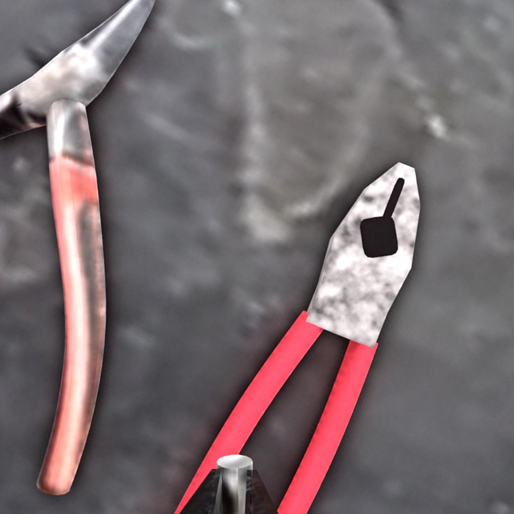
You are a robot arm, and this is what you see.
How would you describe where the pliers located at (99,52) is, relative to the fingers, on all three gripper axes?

Left: 5.0 cm, then up: 11.8 cm, then forward: 6.9 cm

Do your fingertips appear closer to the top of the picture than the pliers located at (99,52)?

No

